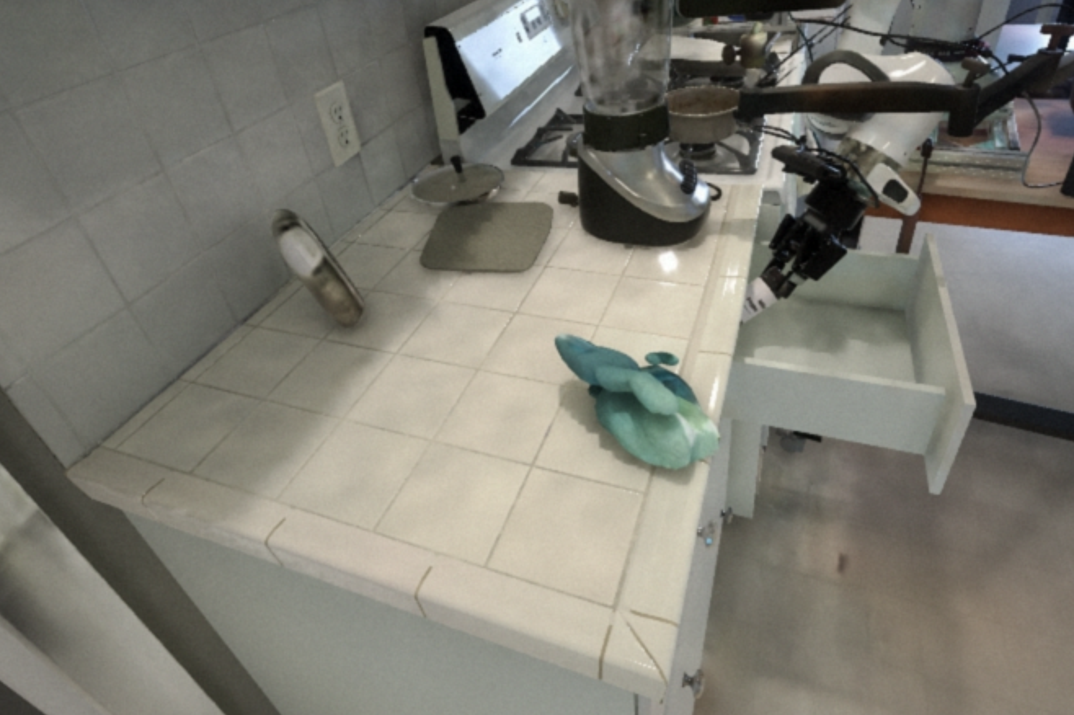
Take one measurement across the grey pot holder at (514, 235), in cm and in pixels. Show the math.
Physical span ≈ 18.8 cm
Edges: (429, 236), (548, 236)
Span in pixels = 548 - 429 = 119 px
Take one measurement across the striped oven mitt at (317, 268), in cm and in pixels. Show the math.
Physical span ≈ 17.0 cm
Edges: (273, 212), (358, 321)
Span in pixels = √((358 - 273)² + (321 - 212)²) = 138 px
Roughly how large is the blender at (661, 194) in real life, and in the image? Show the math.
Physical span ≈ 19.0 cm
Edges: (578, 188), (711, 199)
Span in pixels = √((711 - 578)² + (199 - 188)²) = 133 px
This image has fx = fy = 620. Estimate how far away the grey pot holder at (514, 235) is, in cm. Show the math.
Depth = focal length × physical span / span in pixels = 620 × 18.8 / 119 = 97.9 cm
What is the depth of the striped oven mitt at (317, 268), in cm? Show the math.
Depth = focal length × physical span / span in pixels = 620 × 17.0 / 138 = 76.4 cm
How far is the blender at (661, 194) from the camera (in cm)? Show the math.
Depth = focal length × physical span / span in pixels = 620 × 19.0 / 133 = 88.6 cm
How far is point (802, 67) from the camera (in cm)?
149.3
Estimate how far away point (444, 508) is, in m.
0.562
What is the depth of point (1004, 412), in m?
1.590
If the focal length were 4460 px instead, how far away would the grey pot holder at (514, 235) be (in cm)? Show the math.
Depth = focal length × physical span / span in pixels = 4460 × 18.8 / 119 = 704.6 cm
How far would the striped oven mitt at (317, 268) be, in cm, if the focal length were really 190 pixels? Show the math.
Depth = focal length × physical span / span in pixels = 190 × 17.0 / 138 = 23.4 cm
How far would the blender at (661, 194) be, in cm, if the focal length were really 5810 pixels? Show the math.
Depth = focal length × physical span / span in pixels = 5810 × 19.0 / 133 = 830.0 cm
